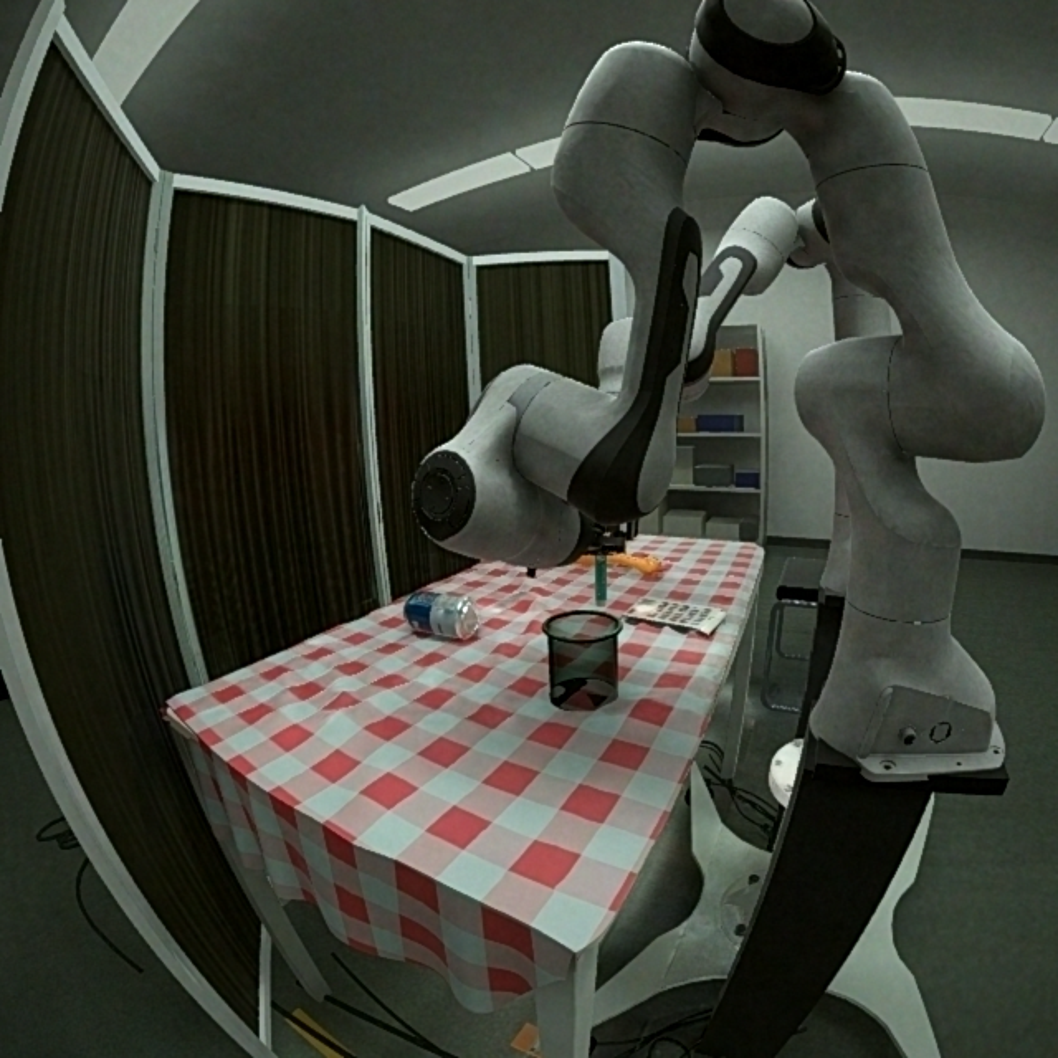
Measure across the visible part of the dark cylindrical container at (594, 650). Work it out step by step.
Physical size ~ 7.6 cm
Edges: (548, 660), (617, 660)
Size in the image = 617 - 548 = 69 px
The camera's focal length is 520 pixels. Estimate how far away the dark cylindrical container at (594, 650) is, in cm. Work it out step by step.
Distance = focal length * physical size / size in the image = 520 * 7.6 / 69 = 57.3 cm
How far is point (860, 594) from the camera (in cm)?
39.6
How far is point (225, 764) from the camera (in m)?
0.451
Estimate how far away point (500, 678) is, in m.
0.640
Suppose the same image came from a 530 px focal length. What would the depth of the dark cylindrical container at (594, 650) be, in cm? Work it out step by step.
Distance = focal length * physical size / size in the image = 530 * 7.6 / 69 = 58.4 cm
